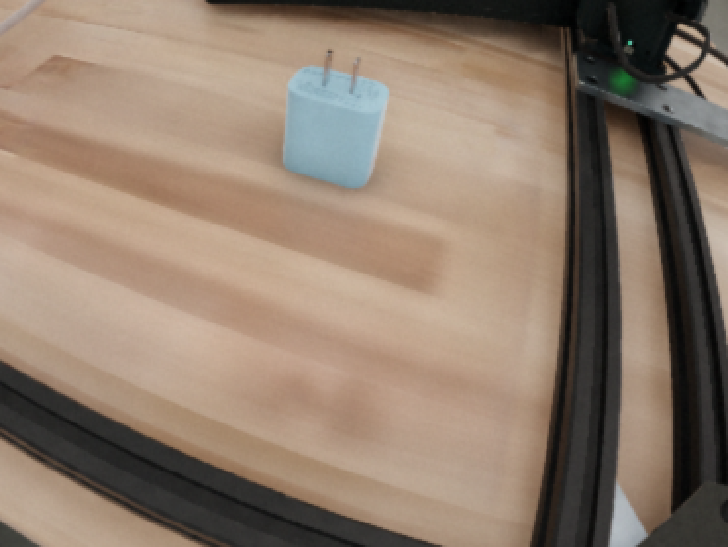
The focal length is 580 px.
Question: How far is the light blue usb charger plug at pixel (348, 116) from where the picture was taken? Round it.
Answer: Looks like 9 inches.

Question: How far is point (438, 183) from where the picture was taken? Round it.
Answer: Looks like 11 inches.

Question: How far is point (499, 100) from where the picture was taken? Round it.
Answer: Looks like 13 inches.

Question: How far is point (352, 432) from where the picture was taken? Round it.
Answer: Looks like 7 inches.

